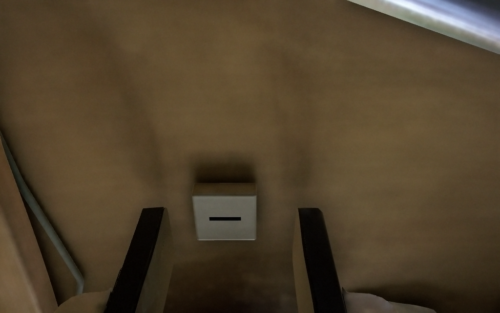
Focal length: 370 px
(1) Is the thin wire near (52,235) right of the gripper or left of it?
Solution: left
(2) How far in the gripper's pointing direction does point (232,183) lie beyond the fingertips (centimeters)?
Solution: 0.8 cm
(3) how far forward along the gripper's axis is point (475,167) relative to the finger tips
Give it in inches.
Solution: 0.4 in
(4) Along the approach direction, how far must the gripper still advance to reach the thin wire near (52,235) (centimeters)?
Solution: 0.6 cm
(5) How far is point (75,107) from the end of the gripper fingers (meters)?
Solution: 0.055 m
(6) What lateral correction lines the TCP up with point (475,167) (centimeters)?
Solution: right: 7.2 cm
